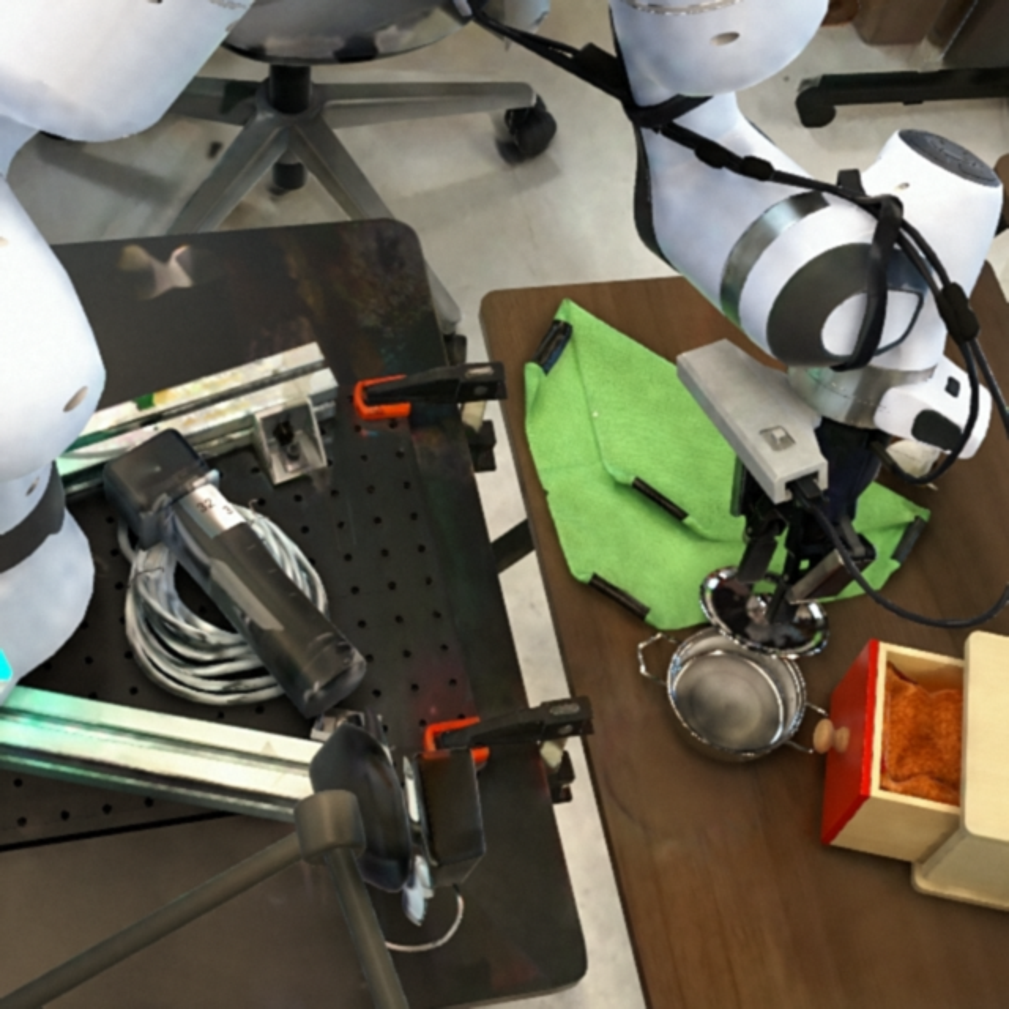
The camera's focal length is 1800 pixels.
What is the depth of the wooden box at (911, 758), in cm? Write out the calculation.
Real span ≈ 16.3 cm
Edge pixels: (911, 649), (911, 885)
Span in the image = 885 − 649 = 236 px
Depth = focal length × real span / span in the image = 1800 × 16.3 / 236 = 124.3 cm
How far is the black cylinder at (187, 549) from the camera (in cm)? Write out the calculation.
Real span ≈ 18.2 cm
Edge pixels: (129, 450), (272, 696)
Span in the image = √((272 − 129)² + (696 − 450)²) = 285 px
Depth = focal length × real span / span in the image = 1800 × 18.2 / 285 = 114.9 cm
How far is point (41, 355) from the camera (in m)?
0.760
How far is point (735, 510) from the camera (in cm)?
126.9
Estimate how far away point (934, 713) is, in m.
1.205
